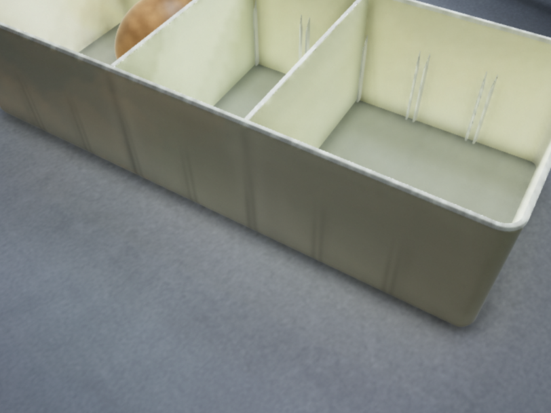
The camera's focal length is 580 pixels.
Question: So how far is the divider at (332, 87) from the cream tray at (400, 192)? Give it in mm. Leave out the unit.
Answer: 107

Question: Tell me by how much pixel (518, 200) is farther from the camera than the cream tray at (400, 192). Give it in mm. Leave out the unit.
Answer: 82

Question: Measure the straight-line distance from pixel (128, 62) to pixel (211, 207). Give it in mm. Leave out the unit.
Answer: 77

